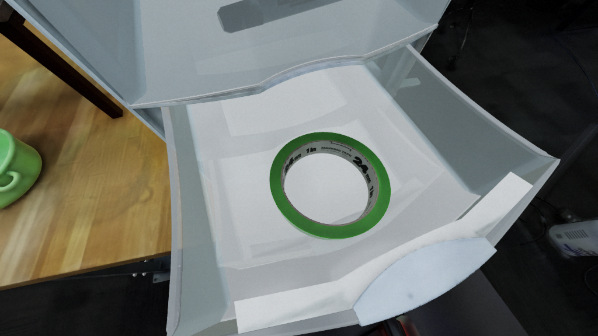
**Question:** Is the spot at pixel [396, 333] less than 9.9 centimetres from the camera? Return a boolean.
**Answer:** false

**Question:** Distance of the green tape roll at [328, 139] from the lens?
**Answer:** 17.8 centimetres

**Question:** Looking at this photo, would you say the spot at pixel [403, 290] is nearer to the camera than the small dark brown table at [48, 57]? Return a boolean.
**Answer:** true

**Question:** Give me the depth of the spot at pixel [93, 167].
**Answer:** 35.7 centimetres

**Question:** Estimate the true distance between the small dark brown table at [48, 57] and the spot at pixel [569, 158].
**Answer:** 224.3 centimetres

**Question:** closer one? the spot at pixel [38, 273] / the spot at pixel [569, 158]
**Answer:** the spot at pixel [38, 273]

